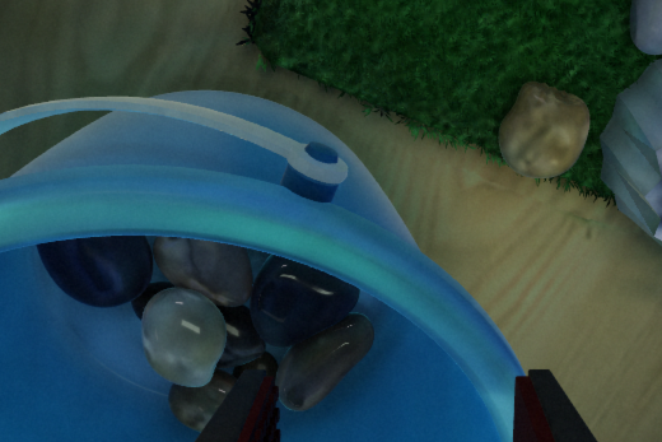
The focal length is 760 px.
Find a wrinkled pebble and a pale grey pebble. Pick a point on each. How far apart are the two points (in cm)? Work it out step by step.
Wrinkled pebble: at (554, 128), depth ≈ 32.7 cm
Pale grey pebble: at (187, 317), depth ≈ 33.0 cm
Offset across the image ≈ 17.8 cm
Depth offset = 33.0 - 32.7 = 0.3 cm
Total distance = √(offset across the image² + depth offset²) = √(17.8² + 0.3²) = 17.8 cm
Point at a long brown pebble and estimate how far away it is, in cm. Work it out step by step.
Position in the image: (304, 361)
Edge pixels: (304, 340), (342, 378)
Apparent size = √((342 - 304)² + (378 - 340)²) = 54 px
Actual size ≈ 2.6 cm
Distance from the camera = focal length · actual size / apparent size = 760 · 2.6 / 54 = 36.6 cm
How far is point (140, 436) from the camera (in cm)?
36.4
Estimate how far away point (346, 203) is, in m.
0.227
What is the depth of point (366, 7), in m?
0.321
